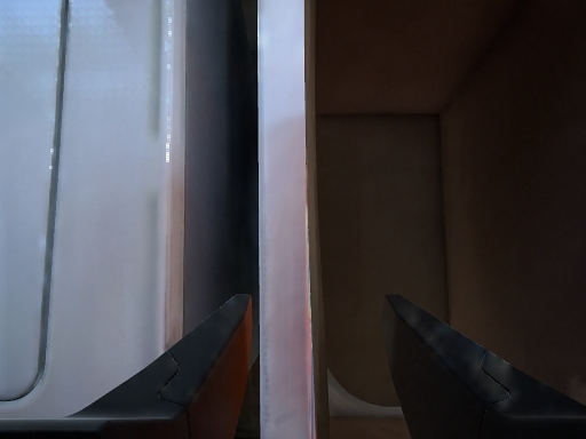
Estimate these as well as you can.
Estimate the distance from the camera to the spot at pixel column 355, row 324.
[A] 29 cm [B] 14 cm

A

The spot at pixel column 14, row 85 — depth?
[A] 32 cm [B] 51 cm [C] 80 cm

A

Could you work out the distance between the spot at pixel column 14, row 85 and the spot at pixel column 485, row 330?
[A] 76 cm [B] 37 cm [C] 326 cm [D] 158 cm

B

